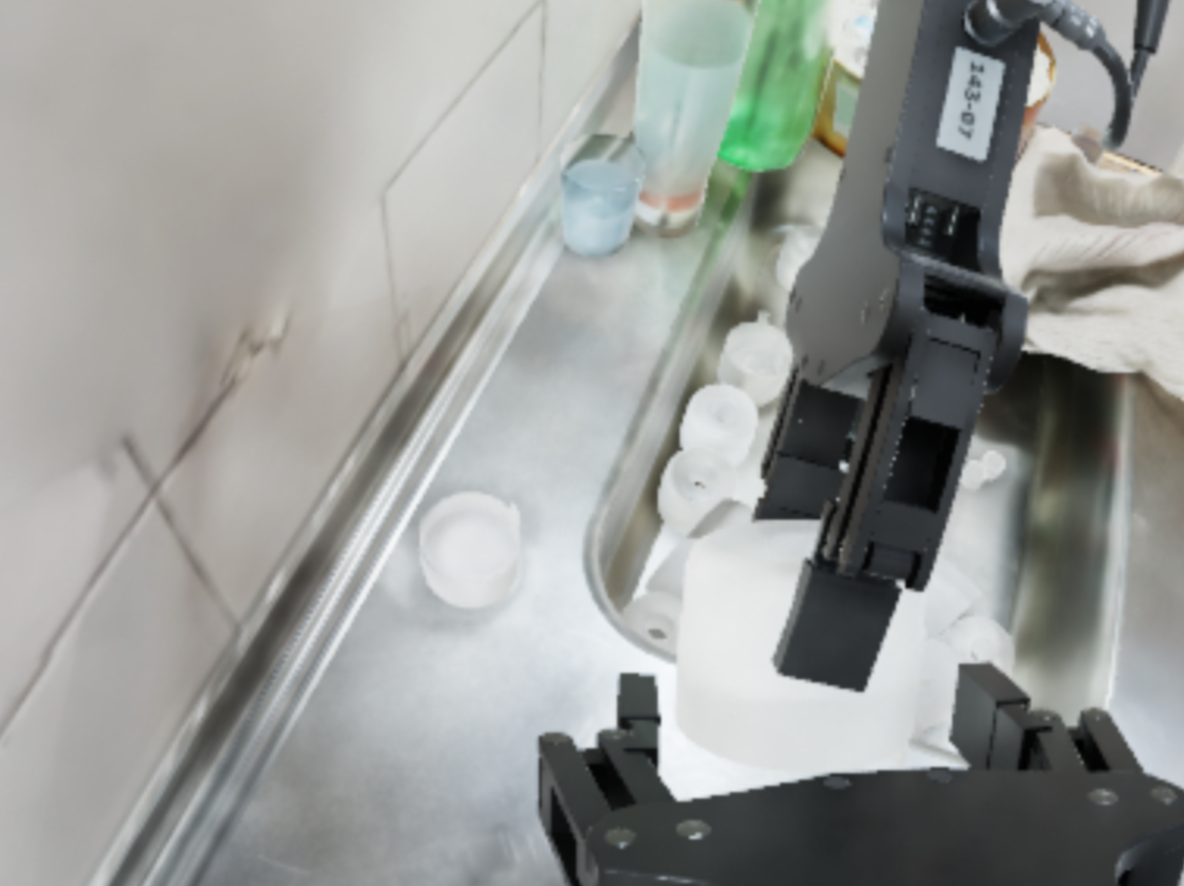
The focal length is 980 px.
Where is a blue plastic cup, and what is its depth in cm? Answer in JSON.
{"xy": [618, 173], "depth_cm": 67.7}
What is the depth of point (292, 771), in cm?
46.2
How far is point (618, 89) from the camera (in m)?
0.789
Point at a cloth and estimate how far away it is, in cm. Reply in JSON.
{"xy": [1079, 248], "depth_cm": 64.8}
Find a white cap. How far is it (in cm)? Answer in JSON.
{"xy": [490, 540], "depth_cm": 52.2}
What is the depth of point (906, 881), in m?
0.102
